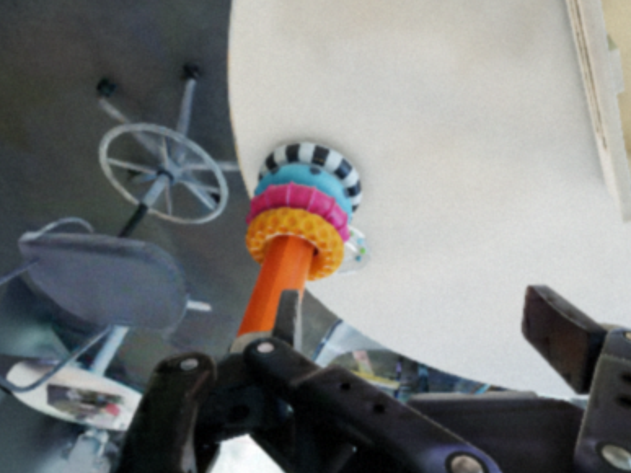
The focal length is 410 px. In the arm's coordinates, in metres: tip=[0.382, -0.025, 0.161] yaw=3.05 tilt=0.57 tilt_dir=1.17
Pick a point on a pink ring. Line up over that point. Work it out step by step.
Pink ring: at (325, 204)
Going straight down, the gripper lands at: (416, 55)
Error right in the picture ≈ -0.059 m
Error up in the picture ≈ -0.101 m
Picture right, in the arm's axes = (cos(yaw), sin(yaw)) = (cos(3.05), sin(3.05)) = (-0.996, 0.091)
Picture up, in the arm's axes = (-sin(yaw), cos(yaw)) = (-0.091, -0.996)
Move = error right × picture right + error up × picture up = -0.059 × (-0.996, 0.091) + (-0.101) × (-0.091, -0.996) = (0.068, 0.095) m
Goal = tip + move = (0.382, -0.025) + (0.068, 0.095) = (0.450, 0.070) m
Length of the move = √(0.068² + 0.095²) = 0.117 m
Lined up already (within 0.02 m)? 0.117 ≥ 0.02, so no
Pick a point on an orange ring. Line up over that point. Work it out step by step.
Orange ring: at (284, 222)
Going straight down, the gripper lands at: (416, 55)
Error right in the picture ≈ -0.088 m
Error up in the picture ≈ -0.099 m
Picture right, in the arm's axes = (cos(yaw), sin(yaw)) = (cos(3.05), sin(3.05)) = (-0.996, 0.091)
Picture up, in the arm's axes = (-sin(yaw), cos(yaw)) = (-0.091, -0.996)
Move = error right × picture right + error up × picture up = -0.088 × (-0.996, 0.091) + (-0.099) × (-0.091, -0.996) = (0.097, 0.091) m
Goal = tip + move = (0.382, -0.025) + (0.097, 0.091) = (0.479, 0.066) m
Length of the move = √(0.097² + 0.091²) = 0.133 m
Lined up already (within 0.02 m)? 0.133 ≥ 0.02, so no
